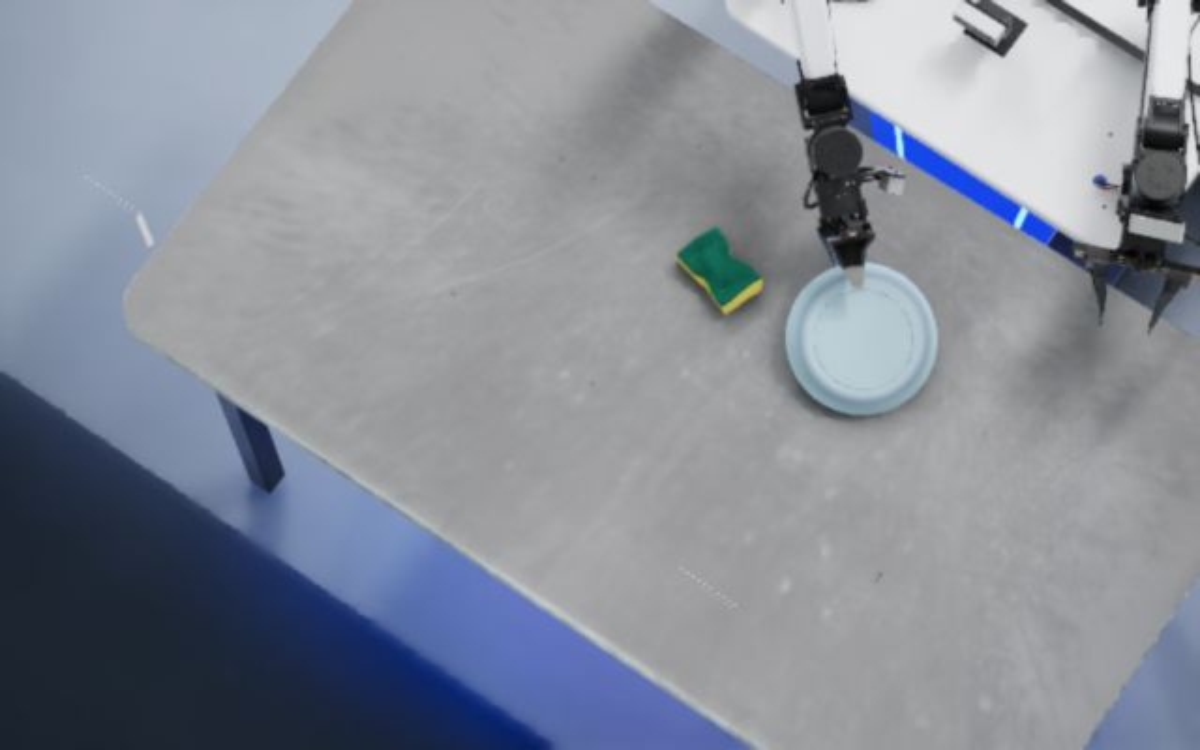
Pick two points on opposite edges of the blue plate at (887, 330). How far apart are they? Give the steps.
Physical size: about 19.5 cm
Edges: (786, 338), (937, 338)
Size in the image = 937 - 786 = 151 px
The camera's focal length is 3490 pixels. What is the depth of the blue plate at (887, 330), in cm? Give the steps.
Depth = focal length * physical size / size in the image = 3490 * 19.5 / 151 = 450.7 cm
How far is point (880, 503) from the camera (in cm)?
447.3
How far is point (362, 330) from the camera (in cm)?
458.0
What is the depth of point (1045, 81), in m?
4.669
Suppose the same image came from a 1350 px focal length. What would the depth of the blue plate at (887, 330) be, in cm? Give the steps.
Depth = focal length * physical size / size in the image = 1350 * 19.5 / 151 = 174.3 cm
